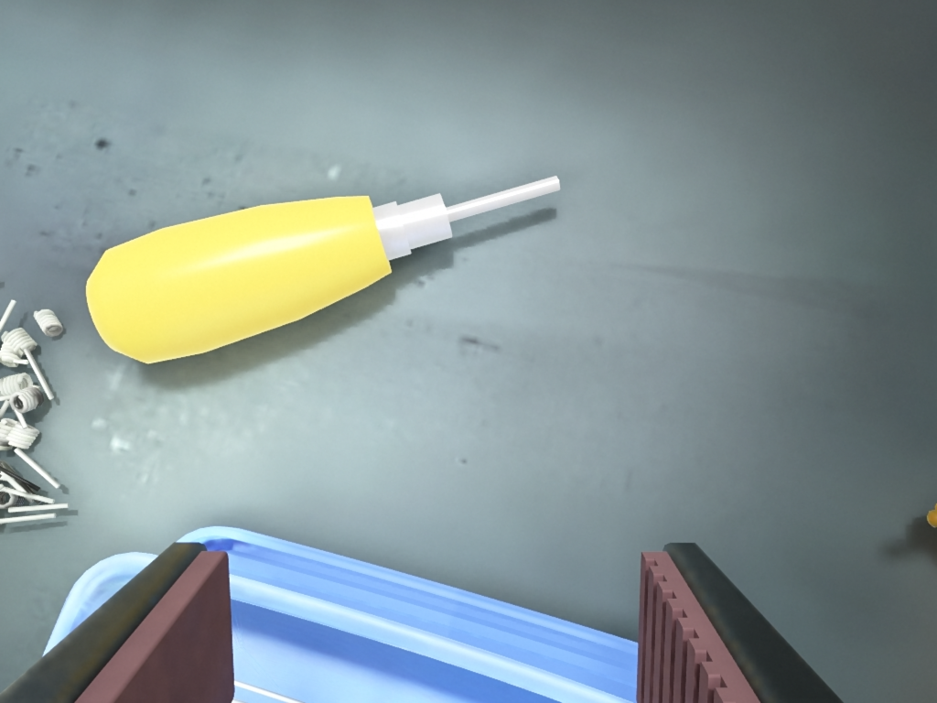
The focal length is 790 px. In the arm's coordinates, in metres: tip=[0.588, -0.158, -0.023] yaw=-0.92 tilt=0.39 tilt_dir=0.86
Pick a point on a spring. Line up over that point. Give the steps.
Spring: pixel (11, 348)
Where the gripper would land: (471, 585)
Error right in the image ≈ -0.099 m
Error up in the image ≈ 0.049 m
Image right, in the arm's axes = (cos(yaw), sin(yaw)) = (cos(-0.92), sin(-0.92)) = (0.606, -0.796)
Image up, in the arm's axes = (-sin(yaw), cos(yaw)) = (0.796, 0.606)
Move = error right * image right + error up * image up = -0.099 * (0.606, -0.796) + 0.049 * (0.796, 0.606) = (-0.021, 0.108) m
New position = tip + move = (0.588, -0.158) + (-0.021, 0.108) = (0.567, -0.050) m
Length of the move = sqrt((-0.021)^2 + 0.108^2) = 0.110 m
Already lined up (within 0.02 m)? 0.110 >= 0.02, so no
